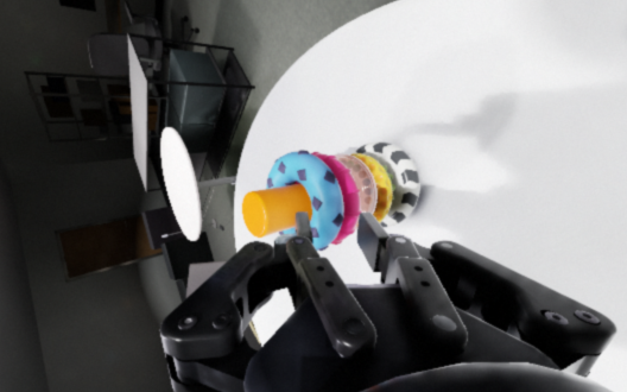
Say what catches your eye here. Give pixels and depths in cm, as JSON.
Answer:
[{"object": "blue ring", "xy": [315, 170], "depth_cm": 22.0}]

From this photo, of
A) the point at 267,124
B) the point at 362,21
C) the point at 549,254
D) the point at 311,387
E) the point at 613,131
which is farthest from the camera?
the point at 267,124

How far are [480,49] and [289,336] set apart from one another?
28.8 cm

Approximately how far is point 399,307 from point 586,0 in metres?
0.257

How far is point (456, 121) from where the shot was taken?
0.917 feet

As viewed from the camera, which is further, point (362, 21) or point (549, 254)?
point (362, 21)

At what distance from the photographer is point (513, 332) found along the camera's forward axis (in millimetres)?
94

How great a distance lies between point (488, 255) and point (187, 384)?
0.955ft

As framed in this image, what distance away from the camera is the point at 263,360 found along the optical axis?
0.065 metres

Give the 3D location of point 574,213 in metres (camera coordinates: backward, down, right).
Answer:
(-0.230, 0.017, 0.199)

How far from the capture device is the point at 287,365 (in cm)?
6.4

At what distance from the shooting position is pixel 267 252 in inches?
4.43

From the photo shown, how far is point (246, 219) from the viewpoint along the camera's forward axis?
0.750 feet

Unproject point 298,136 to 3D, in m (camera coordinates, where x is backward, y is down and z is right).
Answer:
(-0.454, -0.096, -0.032)

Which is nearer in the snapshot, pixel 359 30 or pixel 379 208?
pixel 379 208

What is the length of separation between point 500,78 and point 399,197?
131 mm

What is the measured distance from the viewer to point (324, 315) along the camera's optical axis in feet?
0.247

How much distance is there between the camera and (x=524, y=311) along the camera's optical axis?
0.090 m
